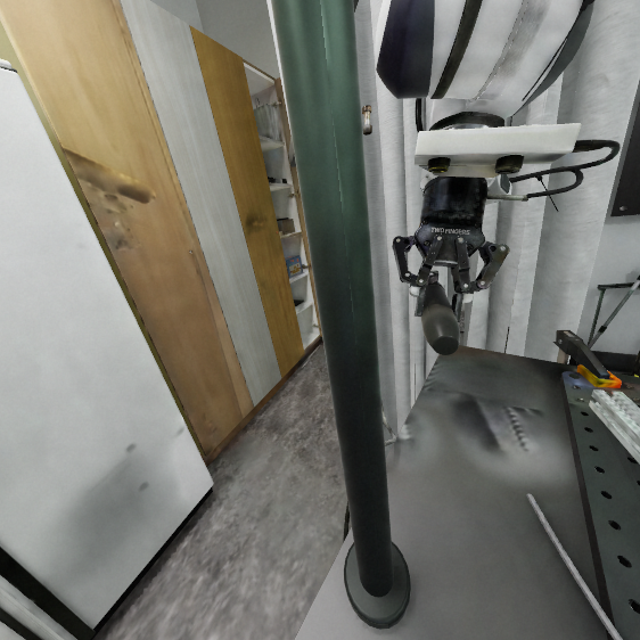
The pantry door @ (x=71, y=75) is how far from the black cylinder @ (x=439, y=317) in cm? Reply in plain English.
Straight line: 133.7 cm.
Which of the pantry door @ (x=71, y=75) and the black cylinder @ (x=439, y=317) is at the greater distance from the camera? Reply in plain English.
The pantry door is farther.
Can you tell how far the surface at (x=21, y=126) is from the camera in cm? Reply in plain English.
Depth: 60.5 cm.
